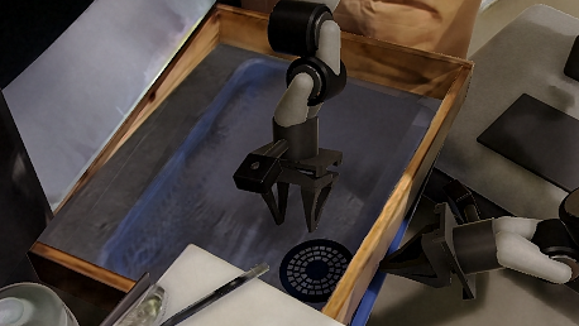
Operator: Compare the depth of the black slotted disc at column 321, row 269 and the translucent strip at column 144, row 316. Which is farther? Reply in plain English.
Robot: Between the black slotted disc at column 321, row 269 and the translucent strip at column 144, row 316, the greater distance from the camera belongs to the black slotted disc.
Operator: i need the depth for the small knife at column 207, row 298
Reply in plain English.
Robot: The small knife at column 207, row 298 appears at a camera distance of 0.681 meters.
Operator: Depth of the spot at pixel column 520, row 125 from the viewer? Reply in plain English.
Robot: The spot at pixel column 520, row 125 sits 1.131 meters from the camera.
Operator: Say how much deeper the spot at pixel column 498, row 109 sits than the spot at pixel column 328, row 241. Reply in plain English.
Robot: The spot at pixel column 498, row 109 is farther from the camera than the spot at pixel column 328, row 241 by 0.254 meters.
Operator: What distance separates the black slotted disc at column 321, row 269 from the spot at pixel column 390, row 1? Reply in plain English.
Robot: The straight-line distance between the black slotted disc at column 321, row 269 and the spot at pixel column 390, row 1 is 0.604 meters.
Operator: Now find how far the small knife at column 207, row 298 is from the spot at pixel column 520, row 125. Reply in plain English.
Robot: The estimated distance from the small knife at column 207, row 298 to the spot at pixel column 520, row 125 is 0.672 meters.
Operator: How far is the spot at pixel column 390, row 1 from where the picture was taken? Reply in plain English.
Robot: The distance between the camera and the spot at pixel column 390, row 1 comes out to 1.271 meters.
